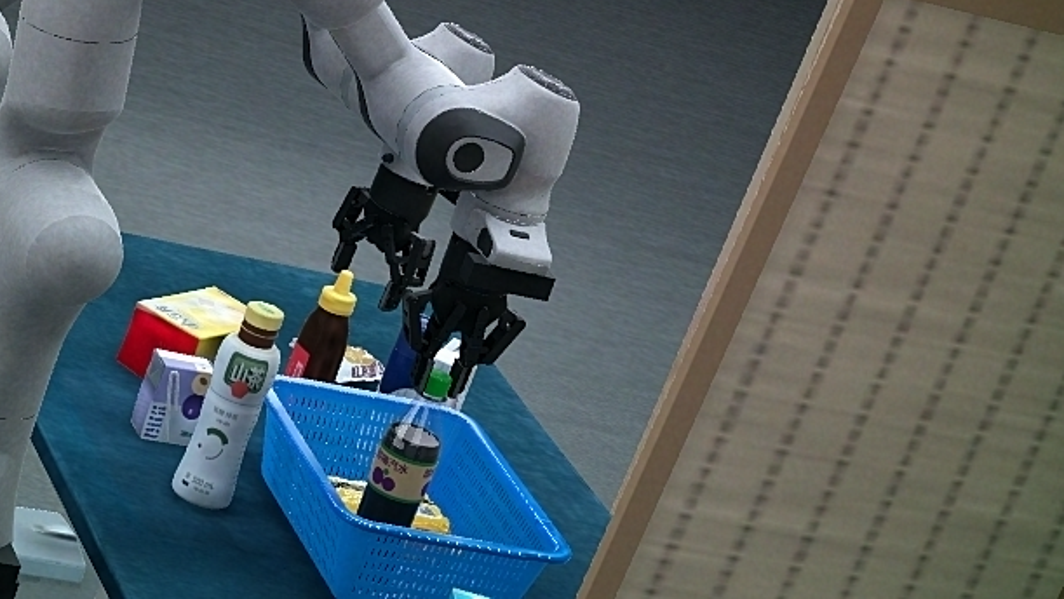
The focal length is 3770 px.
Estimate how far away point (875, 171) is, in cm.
294.1
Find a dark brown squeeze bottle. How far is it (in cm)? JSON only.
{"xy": [314, 338], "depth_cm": 423.5}
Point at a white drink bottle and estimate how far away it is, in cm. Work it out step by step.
Pixel: (216, 467)
Edge pixels: (197, 504), (259, 328)
Span in the image = sqrt((259 - 197)**2 + (504 - 328)**2) = 187 px
Real span ~ 20.2 cm
Distance = focal length * real span / span in the image = 3770 * 20.2 / 187 = 407.2 cm
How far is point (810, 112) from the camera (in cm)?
289.2
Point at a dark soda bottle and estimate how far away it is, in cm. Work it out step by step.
Pixel: (413, 465)
Edge pixels: (378, 449), (435, 468)
Span in the image = sqrt((435 - 378)**2 + (468 - 449)**2) = 60 px
Real span ~ 6.1 cm
Distance = focal length * real span / span in the image = 3770 * 6.1 / 60 = 383.3 cm
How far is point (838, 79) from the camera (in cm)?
288.8
